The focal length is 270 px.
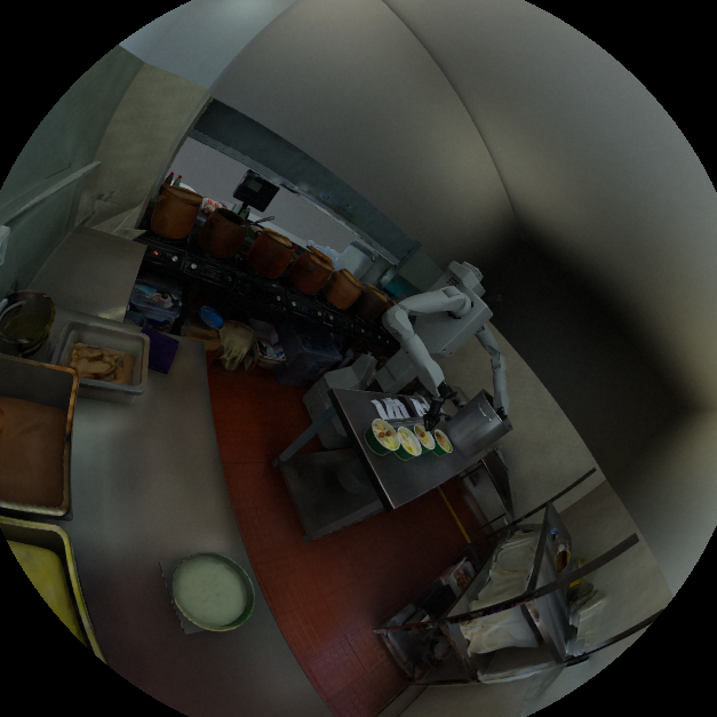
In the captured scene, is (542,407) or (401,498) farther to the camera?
(542,407)

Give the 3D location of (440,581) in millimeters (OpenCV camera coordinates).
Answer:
(627, 1693, 1519)

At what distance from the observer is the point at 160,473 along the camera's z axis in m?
0.48

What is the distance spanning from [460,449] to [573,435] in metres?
1.88

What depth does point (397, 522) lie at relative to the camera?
6.172ft

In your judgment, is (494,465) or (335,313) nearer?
(335,313)

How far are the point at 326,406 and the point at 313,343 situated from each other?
0.51 m

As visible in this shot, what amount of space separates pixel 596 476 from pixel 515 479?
1.03m

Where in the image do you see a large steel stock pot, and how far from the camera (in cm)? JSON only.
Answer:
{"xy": [485, 425], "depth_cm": 158.9}

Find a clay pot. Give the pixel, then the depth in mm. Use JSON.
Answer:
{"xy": [272, 260], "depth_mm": 1488}

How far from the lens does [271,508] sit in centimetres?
133.8

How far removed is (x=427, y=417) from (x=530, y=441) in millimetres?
2250

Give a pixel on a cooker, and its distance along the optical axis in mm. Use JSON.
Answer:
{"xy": [299, 304], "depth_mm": 1736}

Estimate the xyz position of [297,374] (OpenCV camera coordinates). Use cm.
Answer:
(-48.7, 12.9, 215.4)

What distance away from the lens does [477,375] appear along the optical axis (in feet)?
10.69

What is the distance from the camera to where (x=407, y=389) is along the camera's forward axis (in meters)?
3.56

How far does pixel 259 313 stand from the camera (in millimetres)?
2167

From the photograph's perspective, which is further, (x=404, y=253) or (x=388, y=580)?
(x=404, y=253)

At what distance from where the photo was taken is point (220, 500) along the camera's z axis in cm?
54.3

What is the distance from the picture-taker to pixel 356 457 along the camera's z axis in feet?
5.69
